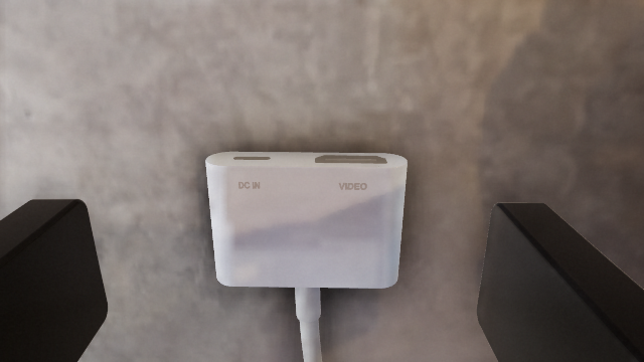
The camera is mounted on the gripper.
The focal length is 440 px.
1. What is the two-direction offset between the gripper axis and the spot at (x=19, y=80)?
5.3 cm to the left, then 2.3 cm up
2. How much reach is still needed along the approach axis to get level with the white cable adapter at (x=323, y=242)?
1.1 cm
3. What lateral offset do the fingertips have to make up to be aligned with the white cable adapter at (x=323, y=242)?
0.5 cm to the right
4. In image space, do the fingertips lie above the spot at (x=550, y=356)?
yes
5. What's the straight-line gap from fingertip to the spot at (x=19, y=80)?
6.1 cm
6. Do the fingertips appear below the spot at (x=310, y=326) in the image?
no
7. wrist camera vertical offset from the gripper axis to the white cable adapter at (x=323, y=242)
0.6 cm down
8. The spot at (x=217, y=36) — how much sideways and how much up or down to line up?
1.4 cm to the left, then 3.1 cm up
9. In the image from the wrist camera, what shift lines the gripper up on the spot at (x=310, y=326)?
0.2 cm to the right, then 2.8 cm down
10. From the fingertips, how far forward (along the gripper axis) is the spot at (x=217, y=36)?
2.0 cm
